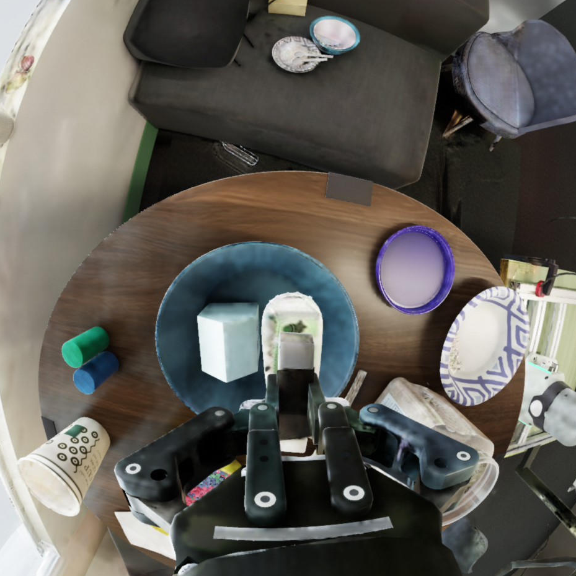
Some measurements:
farther target (pixel [463, 521], the paper cup at [59, 477]):
pixel [463, 521]
farther target (the toy carton at [219, 324], the patterned paper bowl at [488, 327]):
the patterned paper bowl
farther target (pixel [512, 212], the chair at [541, 88]):
pixel [512, 212]
